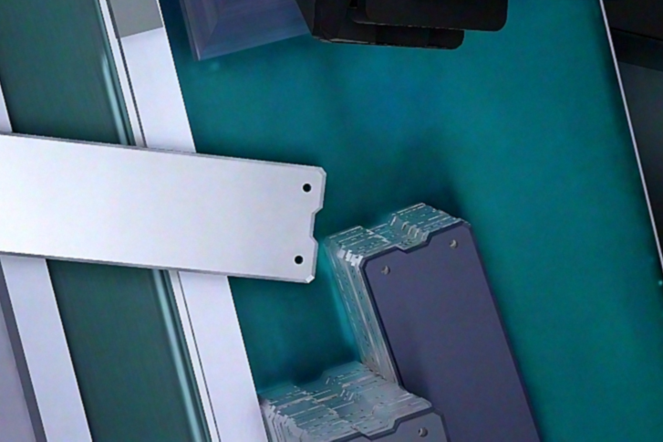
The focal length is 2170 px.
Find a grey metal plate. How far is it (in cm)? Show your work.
Pixel: (138, 194)
Opposite edges: (122, 265), (135, 146)
Size in pixels = √((135 − 122)² + (265 − 146)²) = 120 px
Actual size ≈ 5.2 cm
Depth = focal length × actual size / size in pixels = 2170 × 5.2 / 120 = 94.0 cm
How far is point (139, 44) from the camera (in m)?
0.944
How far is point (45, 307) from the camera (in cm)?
92.8
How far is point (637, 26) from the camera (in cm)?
158.3
